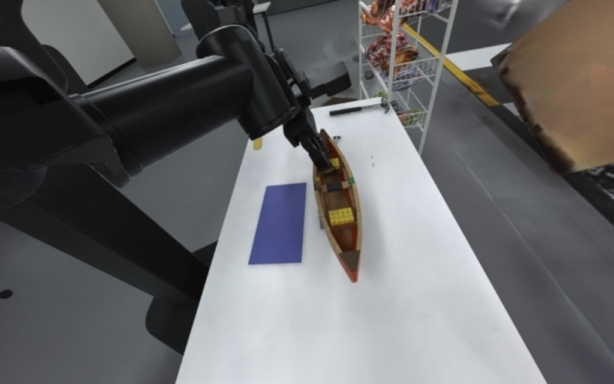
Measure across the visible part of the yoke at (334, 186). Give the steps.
Actual size ≈ 6.7 cm
Endpoints: (321, 188), (350, 184)
Size in the image = √((350 - 321)² + (188 - 184)²) = 29 px
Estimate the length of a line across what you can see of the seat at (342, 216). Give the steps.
Actual size ≈ 6.2 cm
Endpoints: (325, 219), (356, 214)
Size in the image = √((356 - 325)² + (219 - 214)²) = 31 px
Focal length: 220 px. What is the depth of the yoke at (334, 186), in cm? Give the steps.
Distance = focal length · actual size / size in the image = 220 · 6.7 / 29 = 50.8 cm
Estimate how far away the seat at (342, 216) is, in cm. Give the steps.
Distance = focal length · actual size / size in the image = 220 · 6.2 / 31 = 44.0 cm
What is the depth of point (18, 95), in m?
0.133
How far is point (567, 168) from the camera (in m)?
1.294
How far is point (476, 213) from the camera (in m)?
1.335
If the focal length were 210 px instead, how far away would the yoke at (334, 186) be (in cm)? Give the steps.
Distance = focal length · actual size / size in the image = 210 · 6.7 / 29 = 48.5 cm
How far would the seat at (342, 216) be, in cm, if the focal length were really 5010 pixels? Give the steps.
Distance = focal length · actual size / size in the image = 5010 · 6.2 / 31 = 1002.0 cm
